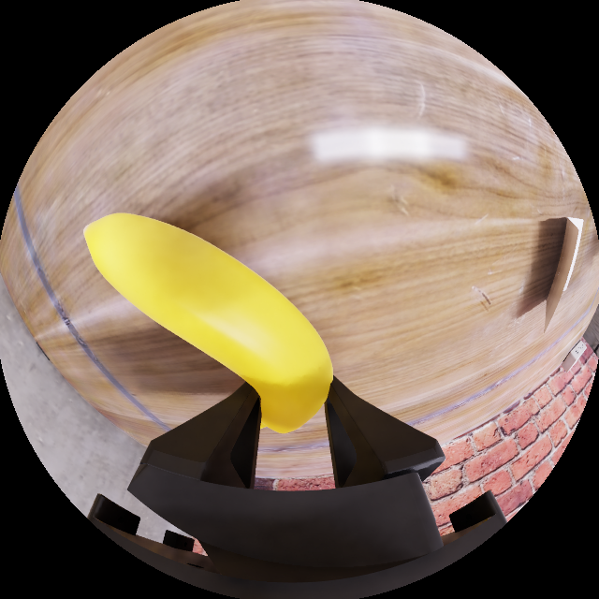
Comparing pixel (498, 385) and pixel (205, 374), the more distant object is pixel (498, 385).
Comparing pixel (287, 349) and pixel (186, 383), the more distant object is pixel (186, 383).
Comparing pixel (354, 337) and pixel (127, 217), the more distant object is pixel (354, 337).
